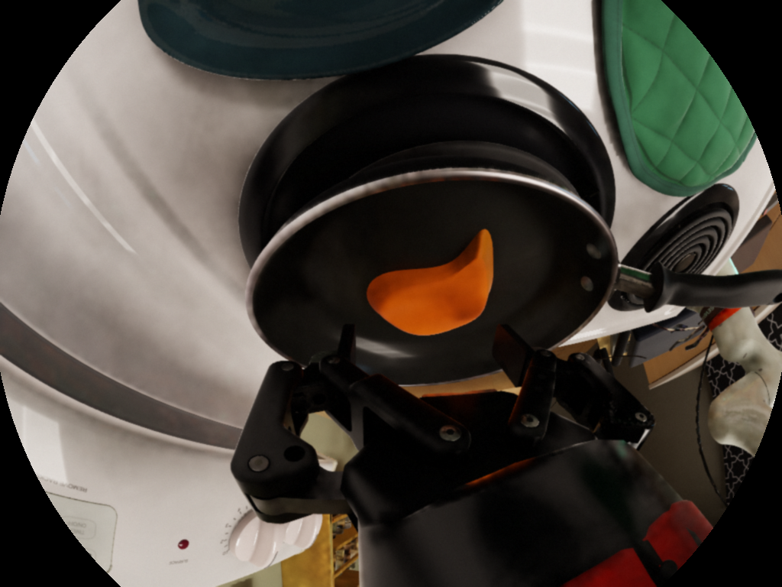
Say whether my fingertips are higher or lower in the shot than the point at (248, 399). Higher
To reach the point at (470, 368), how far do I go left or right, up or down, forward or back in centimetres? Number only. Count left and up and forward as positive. [-5.1, -5.8, 4.2]
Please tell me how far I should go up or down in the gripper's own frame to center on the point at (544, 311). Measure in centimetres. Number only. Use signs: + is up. 0.5
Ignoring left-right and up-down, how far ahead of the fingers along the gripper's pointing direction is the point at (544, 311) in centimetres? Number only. 1.1
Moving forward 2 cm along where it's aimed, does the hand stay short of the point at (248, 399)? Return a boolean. True
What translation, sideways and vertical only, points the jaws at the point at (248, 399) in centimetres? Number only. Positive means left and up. [15.9, -9.8]
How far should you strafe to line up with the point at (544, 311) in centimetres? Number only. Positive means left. -9.4
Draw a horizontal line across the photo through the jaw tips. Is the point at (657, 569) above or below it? Below
